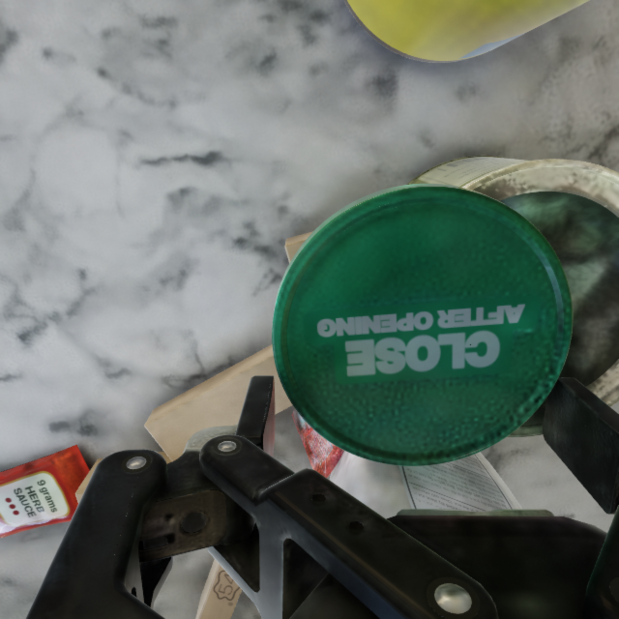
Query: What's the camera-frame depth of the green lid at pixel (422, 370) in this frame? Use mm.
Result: From the lens, the green lid at pixel (422, 370) is about 147 mm away.
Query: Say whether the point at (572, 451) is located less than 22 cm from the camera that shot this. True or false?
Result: true
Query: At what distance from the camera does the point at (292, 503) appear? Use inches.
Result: The z-distance from the camera to the point at (292, 503) is 3.4 in.
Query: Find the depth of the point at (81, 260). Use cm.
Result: The point at (81, 260) is at a depth of 20.4 cm.
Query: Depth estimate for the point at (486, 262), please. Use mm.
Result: The depth of the point at (486, 262) is 136 mm.
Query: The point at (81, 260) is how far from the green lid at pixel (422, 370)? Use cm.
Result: Between the green lid at pixel (422, 370) and the point at (81, 260), the distance is 14.4 cm.
